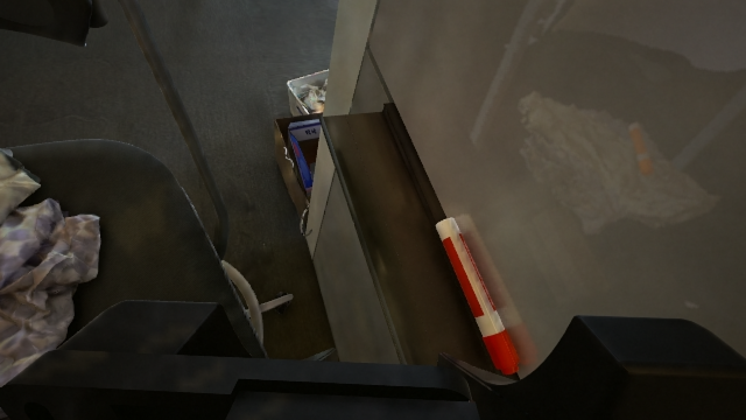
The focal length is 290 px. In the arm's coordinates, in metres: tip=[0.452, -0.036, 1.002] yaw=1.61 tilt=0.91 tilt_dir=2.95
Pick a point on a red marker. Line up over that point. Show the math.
Red marker: at (449, 233)
Where the gripper would land: (303, 354)
Offset right in the picture ≈ 0.064 m
Offset up in the picture ≈ 0.092 m
Picture right, in the arm's axes = (cos(yaw), sin(yaw)) = (cos(1.61), sin(1.61)) = (-0.039, 0.999)
Picture up, in the arm's axes = (-sin(yaw), cos(yaw)) = (-0.999, -0.039)
Move = offset right × picture right + offset up × picture up = 0.064 × (-0.039, 0.999) + 0.092 × (-0.999, -0.039) = (-0.094, 0.060) m
Goal = tip + move = (0.452, -0.036) + (-0.094, 0.060) = (0.358, 0.024) m
Distance to move = √((-0.094)² + 0.060²) = 0.112 m
Lined up to begin with (within 0.02 m)? 0.112 ≥ 0.02, so no
